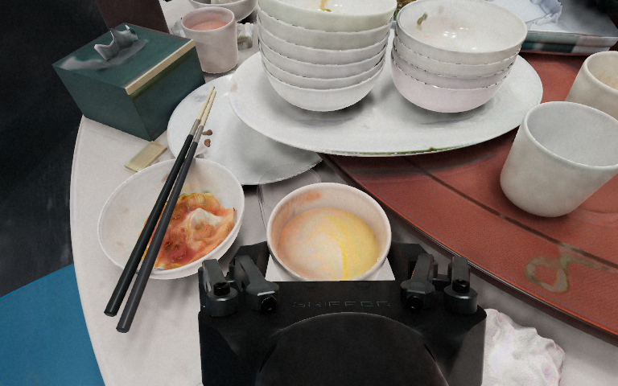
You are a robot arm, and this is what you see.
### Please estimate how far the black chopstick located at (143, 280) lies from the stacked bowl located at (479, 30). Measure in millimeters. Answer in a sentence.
The straight-line distance between the black chopstick located at (143, 280) and the stacked bowl located at (479, 30) is 379 millimetres.

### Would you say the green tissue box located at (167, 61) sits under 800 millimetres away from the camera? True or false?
true

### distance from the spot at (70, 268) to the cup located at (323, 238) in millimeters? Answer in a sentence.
The spot at (70, 268) and the cup located at (323, 238) sit about 669 millimetres from each other.

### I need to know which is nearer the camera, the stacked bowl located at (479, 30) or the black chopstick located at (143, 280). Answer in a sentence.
Of the two, the stacked bowl located at (479, 30) and the black chopstick located at (143, 280), the one nearest the camera is the black chopstick.

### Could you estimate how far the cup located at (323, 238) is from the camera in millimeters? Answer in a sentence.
The distance between the lens and the cup located at (323, 238) is 230 millimetres.

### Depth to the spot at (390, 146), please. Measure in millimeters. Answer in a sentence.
The distance between the lens and the spot at (390, 146) is 312 millimetres.

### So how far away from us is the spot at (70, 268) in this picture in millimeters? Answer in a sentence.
Relative to the camera, the spot at (70, 268) sits at a depth of 692 millimetres.

